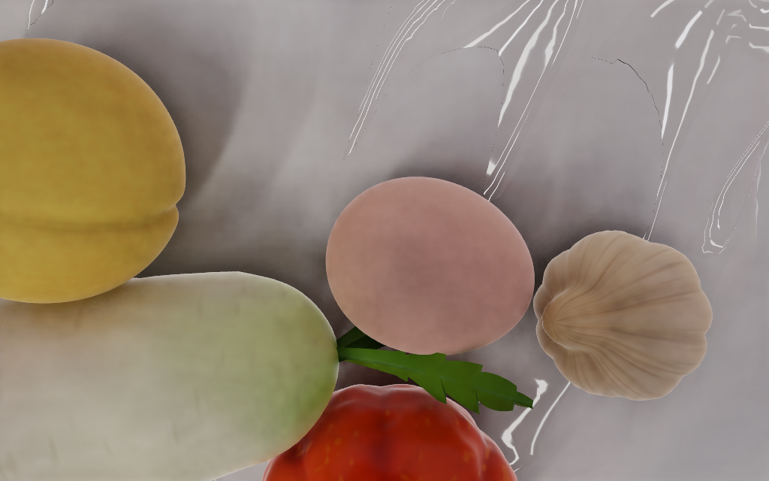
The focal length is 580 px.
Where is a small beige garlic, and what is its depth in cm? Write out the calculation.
Pixel: (646, 293)
Opposite edges: (597, 394), (647, 240)
Size in the image = sqrt((647 - 597)^2 + (394 - 240)^2) = 162 px
Actual size: about 4.3 cm
Distance = focal length * actual size / size in the image = 580 * 4.3 / 162 = 15.4 cm
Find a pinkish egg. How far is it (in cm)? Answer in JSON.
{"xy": [426, 266], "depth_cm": 13.0}
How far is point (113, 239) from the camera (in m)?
0.121
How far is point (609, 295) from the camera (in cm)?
14.3
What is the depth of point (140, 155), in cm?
12.2
